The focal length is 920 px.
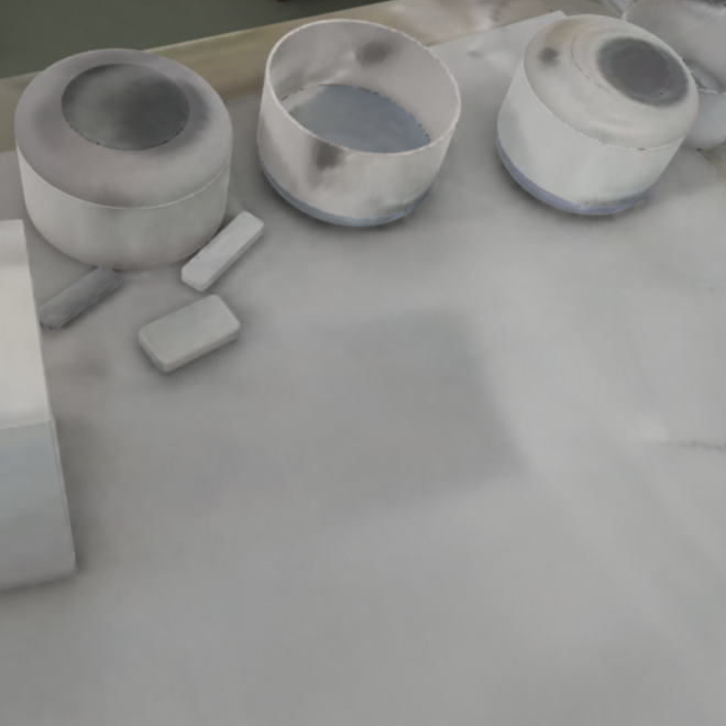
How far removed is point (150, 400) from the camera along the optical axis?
0.585 metres

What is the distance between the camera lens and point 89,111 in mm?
593

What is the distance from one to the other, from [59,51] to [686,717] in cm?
112.6

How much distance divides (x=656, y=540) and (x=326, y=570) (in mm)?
222

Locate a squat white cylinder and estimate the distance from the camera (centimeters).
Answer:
(597,58), 69.1 centimeters

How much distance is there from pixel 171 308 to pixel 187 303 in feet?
0.040

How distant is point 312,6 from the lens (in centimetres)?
141.1

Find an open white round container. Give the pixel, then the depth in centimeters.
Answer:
[333, 95], 74.5 centimeters

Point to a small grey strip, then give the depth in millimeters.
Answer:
(51, 309), 600 millimeters

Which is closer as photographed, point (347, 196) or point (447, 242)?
point (347, 196)

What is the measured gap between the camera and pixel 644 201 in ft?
2.558

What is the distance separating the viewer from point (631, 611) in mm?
572

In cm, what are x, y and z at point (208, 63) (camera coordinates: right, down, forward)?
(-13.0, -25.3, 77.3)

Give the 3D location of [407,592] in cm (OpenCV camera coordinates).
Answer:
(2.7, 13.7, 55.0)

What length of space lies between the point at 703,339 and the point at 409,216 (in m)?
0.247

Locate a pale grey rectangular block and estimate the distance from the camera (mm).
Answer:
[195, 333], 602 mm

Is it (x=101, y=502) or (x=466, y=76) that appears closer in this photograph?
(x=101, y=502)

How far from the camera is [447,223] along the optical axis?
720mm

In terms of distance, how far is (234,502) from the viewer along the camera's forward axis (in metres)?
0.559

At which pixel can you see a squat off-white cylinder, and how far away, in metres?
(160, 121), 0.601 metres

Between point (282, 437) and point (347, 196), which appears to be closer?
point (282, 437)

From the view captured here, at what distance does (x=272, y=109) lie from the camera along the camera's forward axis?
25.05 inches
